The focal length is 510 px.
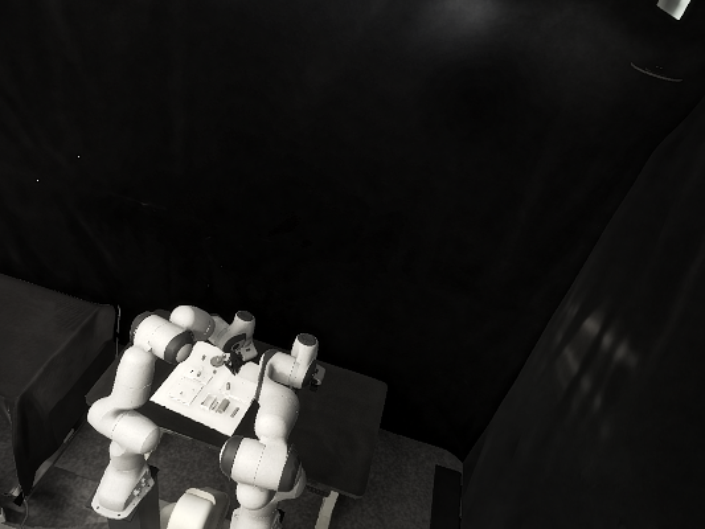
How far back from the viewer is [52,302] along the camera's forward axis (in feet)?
7.97

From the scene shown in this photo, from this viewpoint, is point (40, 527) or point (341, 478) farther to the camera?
point (40, 527)

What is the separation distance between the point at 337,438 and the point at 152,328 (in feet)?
3.23

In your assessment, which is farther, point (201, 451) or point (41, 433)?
point (201, 451)

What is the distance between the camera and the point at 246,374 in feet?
7.64

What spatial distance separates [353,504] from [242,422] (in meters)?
1.02

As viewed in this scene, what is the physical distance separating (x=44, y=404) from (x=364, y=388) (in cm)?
142.7

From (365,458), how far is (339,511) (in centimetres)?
80.3

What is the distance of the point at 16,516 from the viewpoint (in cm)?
238.3

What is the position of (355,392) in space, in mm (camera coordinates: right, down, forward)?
(10, 596, 2395)

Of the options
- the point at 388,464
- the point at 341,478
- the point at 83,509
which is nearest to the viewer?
the point at 341,478

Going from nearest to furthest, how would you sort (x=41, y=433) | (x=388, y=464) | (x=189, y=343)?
(x=189, y=343) < (x=41, y=433) < (x=388, y=464)

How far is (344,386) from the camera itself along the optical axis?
240.5cm

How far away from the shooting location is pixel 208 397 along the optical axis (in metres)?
2.19

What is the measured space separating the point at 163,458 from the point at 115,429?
129.5 cm

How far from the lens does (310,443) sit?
2.14 metres

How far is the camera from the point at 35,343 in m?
2.22

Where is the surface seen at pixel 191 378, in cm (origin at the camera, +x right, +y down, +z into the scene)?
(-71.8, 50.8, 224.9)

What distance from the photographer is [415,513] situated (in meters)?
2.83

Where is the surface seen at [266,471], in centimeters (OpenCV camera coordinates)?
(-22.0, 52.8, 130.0)

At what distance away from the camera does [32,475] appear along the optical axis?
2.28m

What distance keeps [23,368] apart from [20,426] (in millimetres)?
236

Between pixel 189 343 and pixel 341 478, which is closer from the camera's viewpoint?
pixel 189 343
